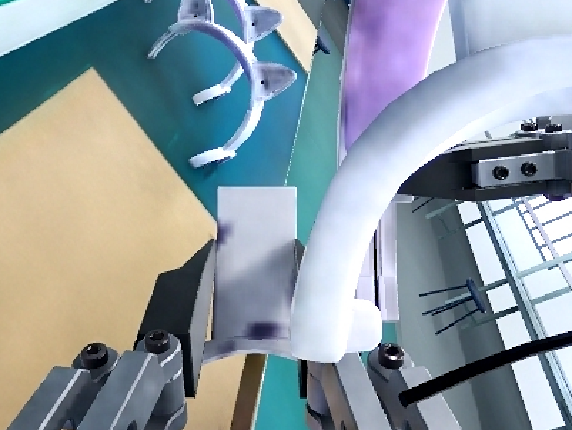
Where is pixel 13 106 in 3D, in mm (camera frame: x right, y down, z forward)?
(-206, -82, 406)

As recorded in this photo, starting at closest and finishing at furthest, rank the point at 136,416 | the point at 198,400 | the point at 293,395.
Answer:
the point at 136,416
the point at 198,400
the point at 293,395

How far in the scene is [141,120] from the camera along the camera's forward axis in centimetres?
55.9

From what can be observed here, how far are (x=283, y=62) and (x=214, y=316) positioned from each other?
1066mm

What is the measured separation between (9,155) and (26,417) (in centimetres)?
33.0

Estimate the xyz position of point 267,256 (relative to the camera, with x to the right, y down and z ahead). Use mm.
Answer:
(-6, 14, 182)

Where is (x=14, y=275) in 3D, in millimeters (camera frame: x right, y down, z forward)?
(-170, 38, 338)

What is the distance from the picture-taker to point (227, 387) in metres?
0.479

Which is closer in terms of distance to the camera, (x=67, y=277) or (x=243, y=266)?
(x=243, y=266)

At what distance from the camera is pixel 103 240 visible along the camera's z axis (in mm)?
423

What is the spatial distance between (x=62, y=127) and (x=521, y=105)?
43.6 centimetres

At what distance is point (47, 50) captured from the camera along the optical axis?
47.3cm

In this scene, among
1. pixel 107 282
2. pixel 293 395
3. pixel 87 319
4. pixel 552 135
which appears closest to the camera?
pixel 552 135

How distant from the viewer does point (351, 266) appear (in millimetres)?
59

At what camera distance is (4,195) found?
35.9 centimetres

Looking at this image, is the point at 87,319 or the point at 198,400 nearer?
the point at 87,319

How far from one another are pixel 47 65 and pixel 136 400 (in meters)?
0.436

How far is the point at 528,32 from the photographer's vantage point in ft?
0.213

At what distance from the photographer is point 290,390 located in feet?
6.759

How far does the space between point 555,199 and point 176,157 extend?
44.4cm

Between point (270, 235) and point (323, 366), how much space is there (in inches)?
2.89

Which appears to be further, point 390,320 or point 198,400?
point 198,400

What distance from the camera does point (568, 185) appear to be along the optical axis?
0.201 meters
